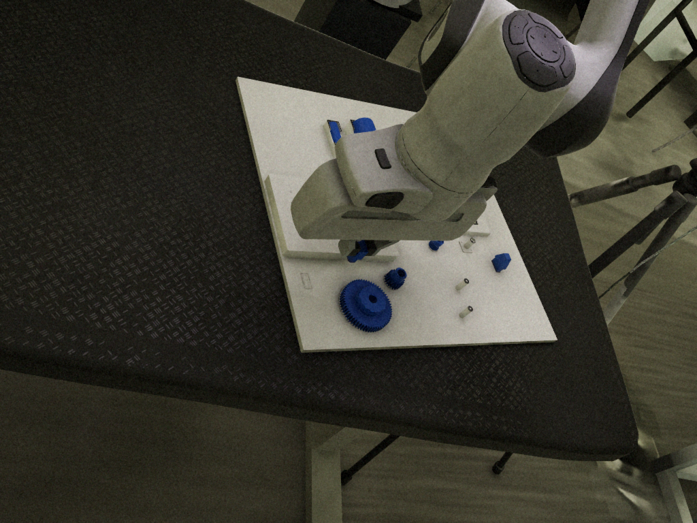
> i need the depth for the surface at (210,232)
Approx. 704 mm.
> the camera and the surface at (1,325) more than 400 mm apart?
Yes.
> Can you tell how far the light stand @ (685,193) is from the camera?
Approx. 1099 mm.
> quick q: the surface at (49,270) farther from cam than the surface at (542,320)?
No.
